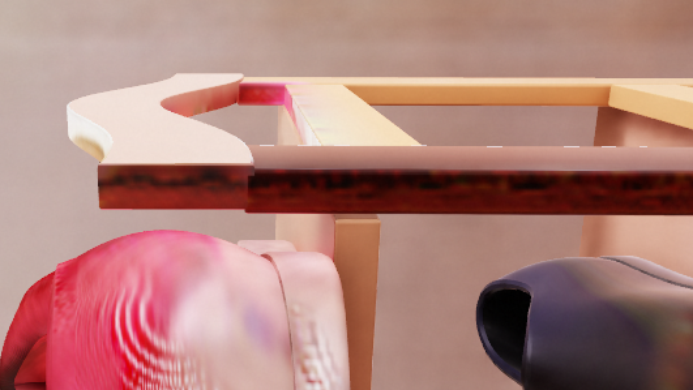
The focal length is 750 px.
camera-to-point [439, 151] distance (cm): 21.9
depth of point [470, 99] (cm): 41.7
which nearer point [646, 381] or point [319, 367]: point [319, 367]
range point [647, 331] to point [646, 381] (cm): 1.9
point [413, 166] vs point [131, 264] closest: point [131, 264]
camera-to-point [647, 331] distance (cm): 29.9
